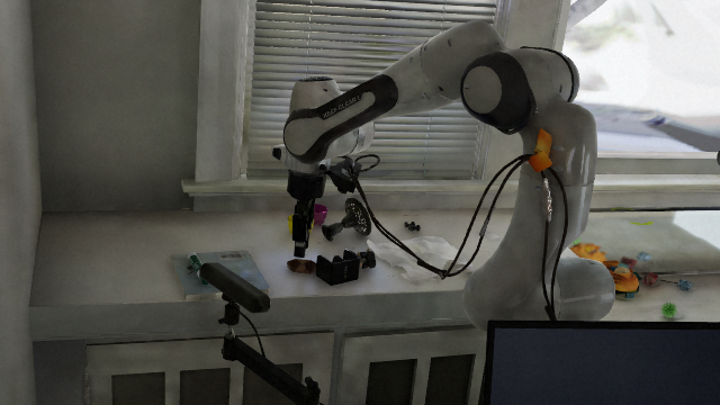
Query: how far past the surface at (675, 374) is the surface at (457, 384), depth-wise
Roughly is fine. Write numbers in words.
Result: Eighty-two centimetres
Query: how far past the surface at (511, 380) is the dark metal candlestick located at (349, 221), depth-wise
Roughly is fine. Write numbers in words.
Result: Ninety centimetres
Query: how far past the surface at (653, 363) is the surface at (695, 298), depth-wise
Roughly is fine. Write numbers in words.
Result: One hundred twenty-eight centimetres
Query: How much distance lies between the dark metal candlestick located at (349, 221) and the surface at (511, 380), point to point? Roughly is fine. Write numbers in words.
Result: Ninety-four centimetres
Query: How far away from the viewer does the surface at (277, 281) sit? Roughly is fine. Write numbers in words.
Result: One hundred seventy-two centimetres
